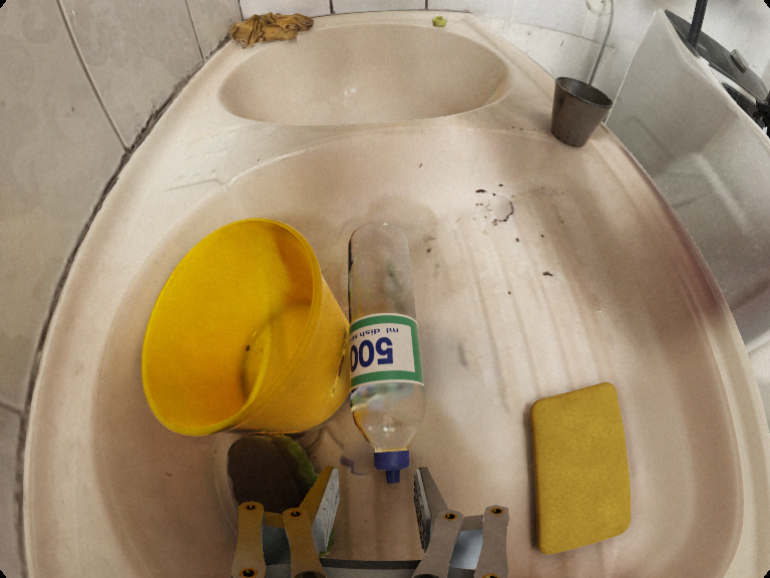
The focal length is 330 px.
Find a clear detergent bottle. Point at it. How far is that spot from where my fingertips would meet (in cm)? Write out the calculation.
Where the fingertips would meet: pixel (376, 485), depth: about 16.9 cm
Clear detergent bottle: pixel (388, 385), depth: about 20.4 cm
Ahead = object depth - fingertip depth = 20.4 - 16.9 = 3.5 cm
Right of the fingertips: about 0.7 cm
Down from the fingertips: about -5.3 cm
Total distance = sqrt(ahead^2 + right^2 + down^2) = sqrt(3.5^2 + 0.7^2 + (-5.3)^2) = 6.4 cm
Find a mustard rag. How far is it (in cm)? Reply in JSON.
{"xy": [272, 28], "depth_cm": 47.0}
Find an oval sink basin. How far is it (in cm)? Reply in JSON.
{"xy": [319, 64], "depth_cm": 56.2}
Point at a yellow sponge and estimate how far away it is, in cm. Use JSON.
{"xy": [564, 520], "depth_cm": 15.7}
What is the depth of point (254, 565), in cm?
7.4
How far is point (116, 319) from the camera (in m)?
0.188
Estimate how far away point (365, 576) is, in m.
0.079
